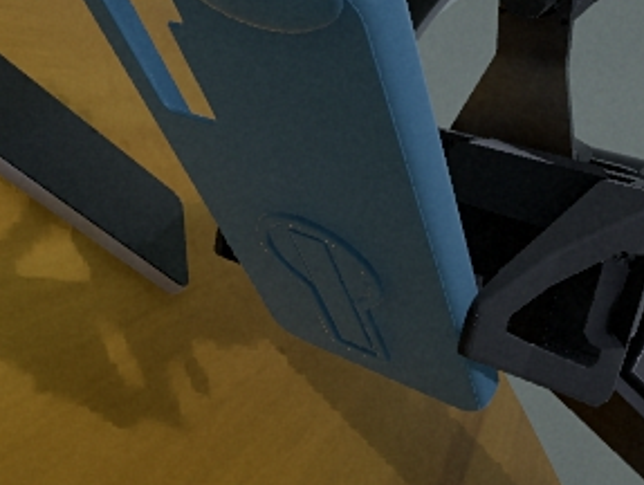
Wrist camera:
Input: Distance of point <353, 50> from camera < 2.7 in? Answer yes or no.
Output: No
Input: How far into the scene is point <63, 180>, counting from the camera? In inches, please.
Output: About 15.5 in
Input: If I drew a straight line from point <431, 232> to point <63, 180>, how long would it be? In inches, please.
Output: About 9.6 in
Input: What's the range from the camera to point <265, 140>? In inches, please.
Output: About 8.0 in
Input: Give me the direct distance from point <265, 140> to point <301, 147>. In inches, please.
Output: About 0.4 in
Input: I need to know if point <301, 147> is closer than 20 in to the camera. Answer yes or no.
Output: Yes
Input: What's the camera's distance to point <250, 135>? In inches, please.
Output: About 8.1 in
